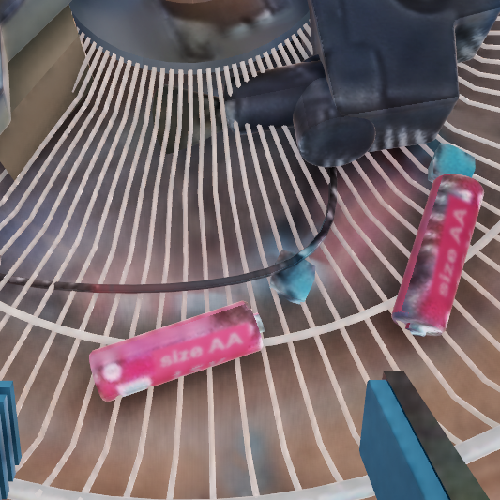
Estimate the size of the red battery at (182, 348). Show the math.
Actual size ≈ 4.6 cm
Edge pixels: (93, 378), (261, 322)
Size in the image = sqrt((261 - 93)^2 + (378 - 322)^2) = 177 px
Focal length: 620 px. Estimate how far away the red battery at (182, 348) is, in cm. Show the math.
Distance = focal length * actual size / size in the image = 620 * 4.6 / 177 = 16.1 cm
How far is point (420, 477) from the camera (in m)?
0.08
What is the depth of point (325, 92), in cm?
17.6
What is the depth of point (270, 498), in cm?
13.1
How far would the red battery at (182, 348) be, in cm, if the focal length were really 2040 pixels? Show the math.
Distance = focal length * actual size / size in the image = 2040 * 4.6 / 177 = 53.0 cm
